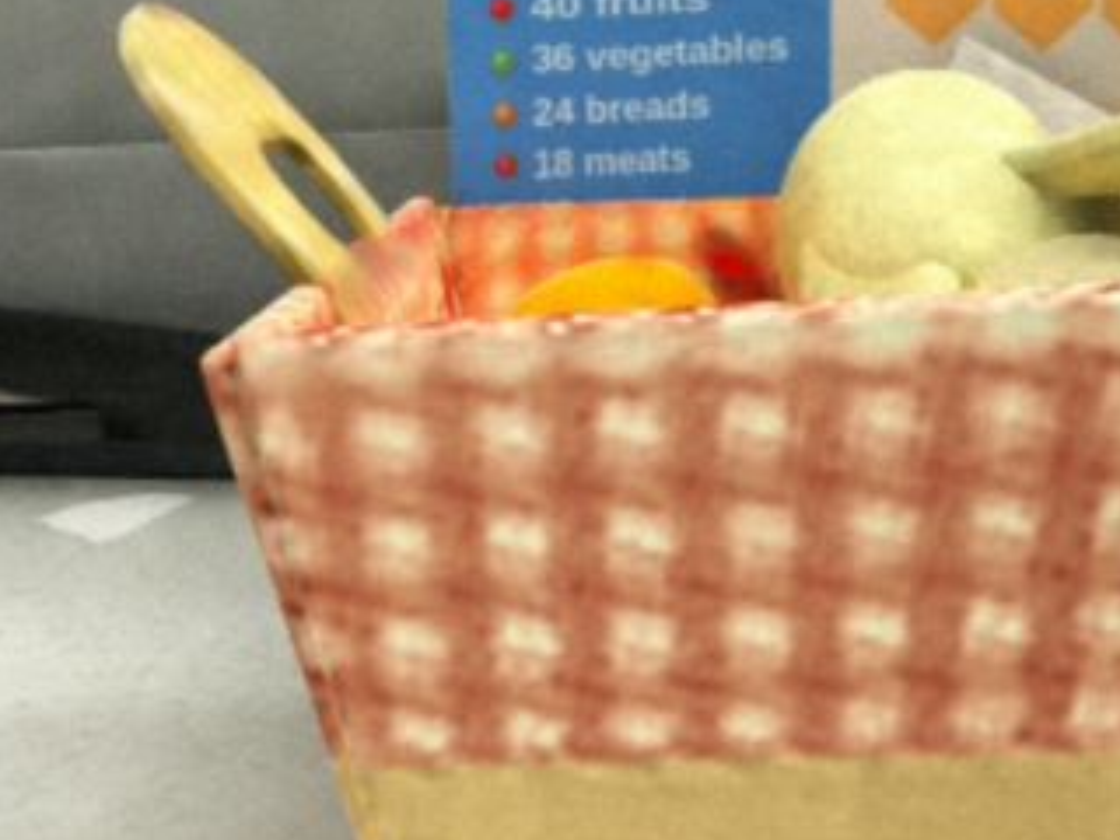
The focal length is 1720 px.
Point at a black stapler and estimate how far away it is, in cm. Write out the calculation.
Pixel: (152, 425)
Opposite edges: (45, 475), (49, 304)
Apparent span = √((49 - 45)² + (475 - 304)²) = 171 px
Real span ≈ 5.5 cm
Depth = focal length × real span / apparent span = 1720 × 5.5 / 171 = 55.3 cm
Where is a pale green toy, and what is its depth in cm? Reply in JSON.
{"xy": [925, 148], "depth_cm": 24.8}
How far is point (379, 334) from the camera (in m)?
0.15
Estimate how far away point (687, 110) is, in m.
0.32
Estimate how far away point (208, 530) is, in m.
0.49
